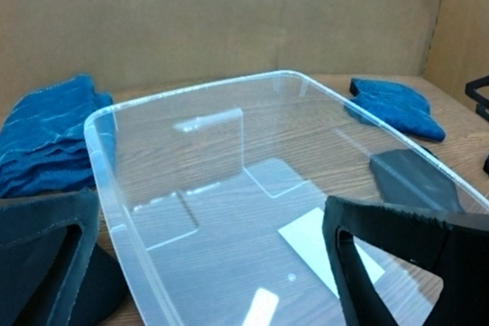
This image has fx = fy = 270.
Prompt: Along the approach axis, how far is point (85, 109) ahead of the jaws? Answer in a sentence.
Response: Depth-wise, along the approach, point (85, 109) lies in front of the fingers by 342 millimeters.

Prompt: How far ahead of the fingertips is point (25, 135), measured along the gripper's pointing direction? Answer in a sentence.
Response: Along the gripper's pointing direction, point (25, 135) lies ahead of the fingertips by 271 millimeters.

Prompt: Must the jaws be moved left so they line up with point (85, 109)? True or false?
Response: True

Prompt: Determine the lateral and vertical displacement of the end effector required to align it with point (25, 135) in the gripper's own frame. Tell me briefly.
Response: Go 323 millimeters to the left and 32 millimeters down.

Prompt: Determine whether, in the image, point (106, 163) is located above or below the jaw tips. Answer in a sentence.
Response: In the image, point (106, 163) is above the jaw tips.

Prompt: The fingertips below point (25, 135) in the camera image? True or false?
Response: True.

